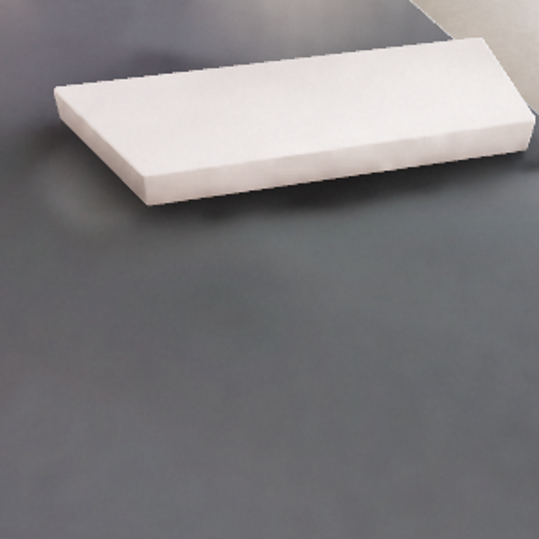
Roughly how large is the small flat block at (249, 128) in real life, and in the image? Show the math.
True size ≈ 7.7 cm
Endpoints: (90, 147), (520, 96)
Apparent size = √((520 − 90)² + (147 − 96)²) = 433 px
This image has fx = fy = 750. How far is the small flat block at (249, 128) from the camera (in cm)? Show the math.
Depth = focal length × true size ÷ apparent size = 750 × 7.7 ÷ 433 = 13.3 cm
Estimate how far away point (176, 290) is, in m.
0.115
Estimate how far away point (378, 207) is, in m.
0.126
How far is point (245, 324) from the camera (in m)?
0.110
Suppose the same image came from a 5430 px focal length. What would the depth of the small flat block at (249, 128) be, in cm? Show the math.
Depth = focal length × true size ÷ apparent size = 5430 × 7.7 ÷ 433 = 96.6 cm
